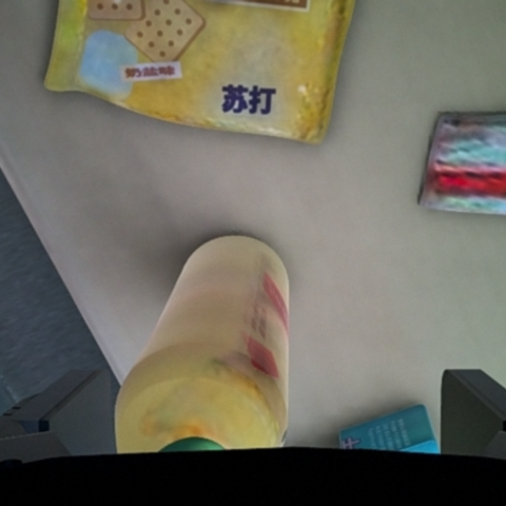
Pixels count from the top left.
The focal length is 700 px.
What is the up/down distance the TCP must travel in the tool frame to align with the spot at (358,153)? I need it in cm. Answer: up: 7.3
Are you pointing at the yellow bottle near (202,350) closely enough that the miss is under 5 cm? Answer: Yes.
On the wrist camera, does the arm need to shift up or down to be pointed dead at the spot at (133,24)? Answer: up
quick check: the spot at (133,24) left or right of the tool tip Answer: left
Tell me the sideways offset of the spot at (358,153) relative to the end effector. I need it in cm. Answer: right: 4.7
I'd like the distance from the camera to the yellow bottle near (202,350). I need it in cm. Number only. Answer: 25.2
